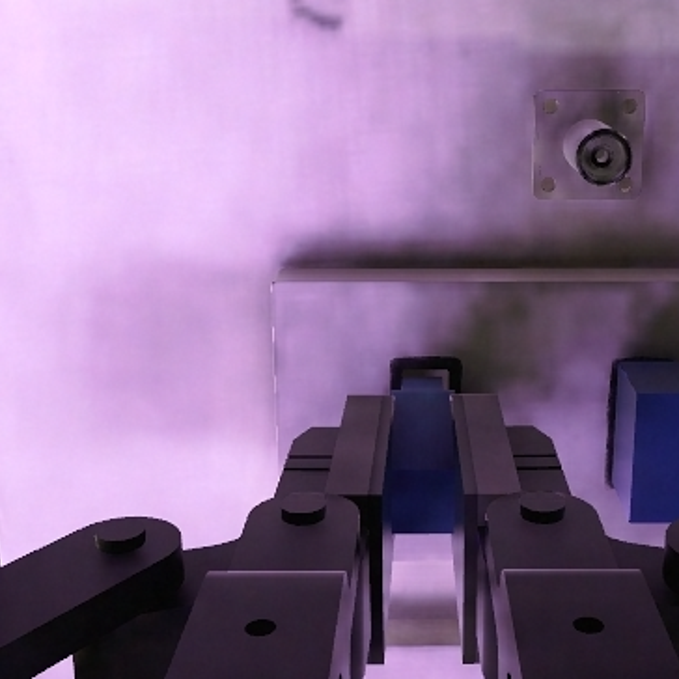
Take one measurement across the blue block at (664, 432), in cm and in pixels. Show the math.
Physical size ≈ 2.5 cm
Endpoints: (660, 523), (668, 362)
Apparent size = √((668 − 660)² + (523 − 362)²) = 161 px
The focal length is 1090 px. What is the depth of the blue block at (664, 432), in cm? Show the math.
Depth = focal length × physical size / apparent size = 1090 × 2.5 / 161 = 16.9 cm
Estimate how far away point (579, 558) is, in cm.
10.7
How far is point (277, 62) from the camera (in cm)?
17.1
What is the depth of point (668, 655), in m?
0.082
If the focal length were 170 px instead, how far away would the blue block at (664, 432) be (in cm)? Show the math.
Depth = focal length × physical size / apparent size = 170 × 2.5 / 161 = 2.6 cm
